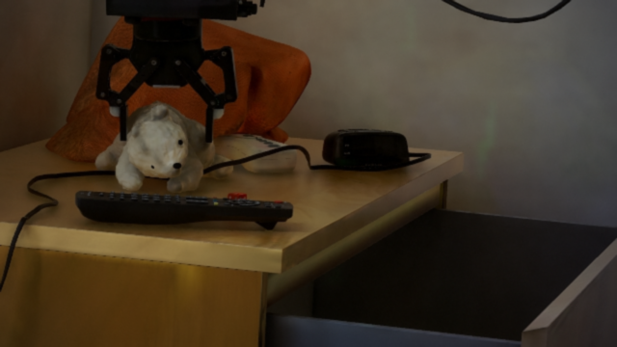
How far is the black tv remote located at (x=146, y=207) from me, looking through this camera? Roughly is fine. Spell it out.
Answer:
eight feet
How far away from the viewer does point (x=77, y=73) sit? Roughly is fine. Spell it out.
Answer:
ten feet
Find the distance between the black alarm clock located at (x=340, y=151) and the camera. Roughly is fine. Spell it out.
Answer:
nine feet
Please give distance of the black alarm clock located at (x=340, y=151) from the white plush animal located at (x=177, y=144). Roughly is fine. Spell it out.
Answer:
one foot
